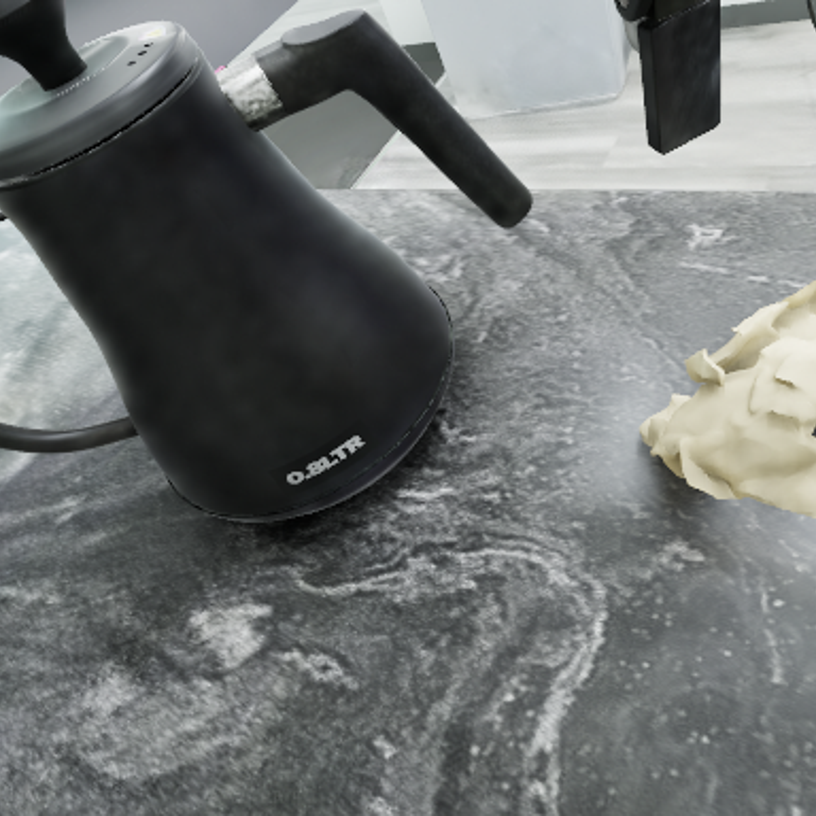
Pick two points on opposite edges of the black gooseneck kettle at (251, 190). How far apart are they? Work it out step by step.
Physical span ≈ 17.5 cm
Opposite edges: (165, 476), (302, 25)
Span in the image = √((302 - 165)² + (476 - 25)²) = 471 px
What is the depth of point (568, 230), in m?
0.349
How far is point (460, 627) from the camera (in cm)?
23.1
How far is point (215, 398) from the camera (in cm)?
23.2
